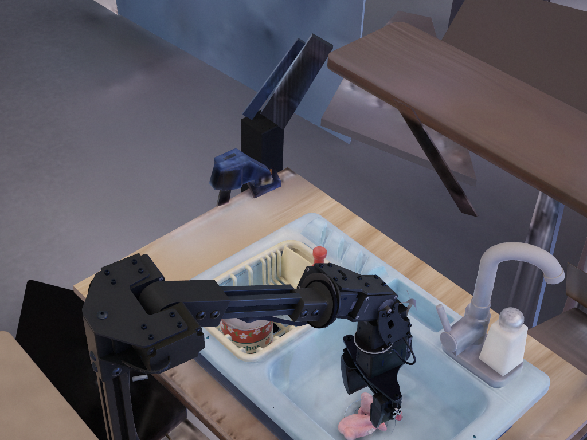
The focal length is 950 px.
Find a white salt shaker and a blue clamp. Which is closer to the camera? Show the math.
White salt shaker: at (509, 340), depth ≈ 101.6 cm
Blue clamp: at (237, 164), depth ≈ 136.0 cm
Comparison: 101.6 < 136.0
Answer: white salt shaker
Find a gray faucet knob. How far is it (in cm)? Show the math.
Position in the image: (444, 337)
Edges: (436, 306), (451, 351)
Size in the image = √((451 - 436)² + (351 - 306)²) = 47 px
True size ≈ 5.5 cm
Depth = focal length · true size / size in the image = 950 · 5.5 / 47 = 111.2 cm
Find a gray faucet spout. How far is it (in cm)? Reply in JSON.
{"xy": [484, 294], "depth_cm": 103.5}
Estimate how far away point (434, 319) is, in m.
1.159
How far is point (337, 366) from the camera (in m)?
1.140
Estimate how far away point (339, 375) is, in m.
1.129
